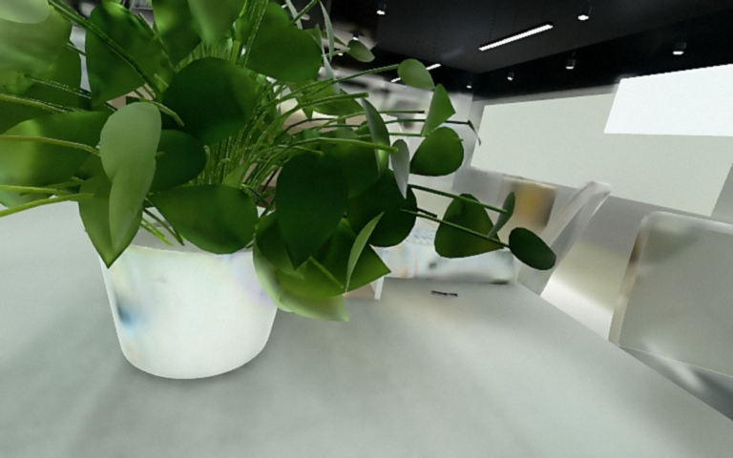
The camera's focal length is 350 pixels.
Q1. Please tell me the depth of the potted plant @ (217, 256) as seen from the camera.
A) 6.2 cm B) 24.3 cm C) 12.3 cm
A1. B

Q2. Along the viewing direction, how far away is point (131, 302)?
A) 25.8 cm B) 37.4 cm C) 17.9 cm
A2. A

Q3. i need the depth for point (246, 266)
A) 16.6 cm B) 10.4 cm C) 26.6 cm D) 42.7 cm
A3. C

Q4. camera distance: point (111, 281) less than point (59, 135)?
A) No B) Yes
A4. A

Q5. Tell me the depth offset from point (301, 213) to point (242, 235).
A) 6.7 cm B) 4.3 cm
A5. B

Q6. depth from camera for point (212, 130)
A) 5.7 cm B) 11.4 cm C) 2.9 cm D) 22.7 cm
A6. D

